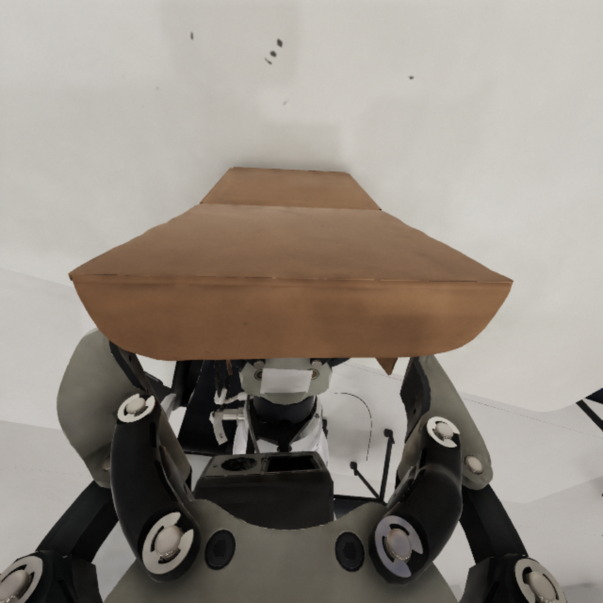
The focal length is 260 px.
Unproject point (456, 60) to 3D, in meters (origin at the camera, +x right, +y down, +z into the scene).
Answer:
(0.087, -0.135, 0.147)

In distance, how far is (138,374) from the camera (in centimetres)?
9.4

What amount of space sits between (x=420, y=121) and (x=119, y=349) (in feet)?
0.655

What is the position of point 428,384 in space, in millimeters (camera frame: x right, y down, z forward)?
(46, 30, 95)

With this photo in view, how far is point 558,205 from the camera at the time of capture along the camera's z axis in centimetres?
20.0

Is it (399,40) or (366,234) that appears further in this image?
(399,40)

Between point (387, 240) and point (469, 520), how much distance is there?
80mm

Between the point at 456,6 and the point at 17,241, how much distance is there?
318mm

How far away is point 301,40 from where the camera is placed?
139mm

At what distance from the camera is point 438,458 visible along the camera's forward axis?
6.6 cm

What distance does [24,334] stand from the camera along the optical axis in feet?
3.897

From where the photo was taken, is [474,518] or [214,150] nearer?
[474,518]

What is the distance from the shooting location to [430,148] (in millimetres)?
172

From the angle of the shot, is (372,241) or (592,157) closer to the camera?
(372,241)

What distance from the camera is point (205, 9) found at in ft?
0.430

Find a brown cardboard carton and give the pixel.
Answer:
[320,243]

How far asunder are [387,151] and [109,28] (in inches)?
6.47

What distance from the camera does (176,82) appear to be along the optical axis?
0.147m
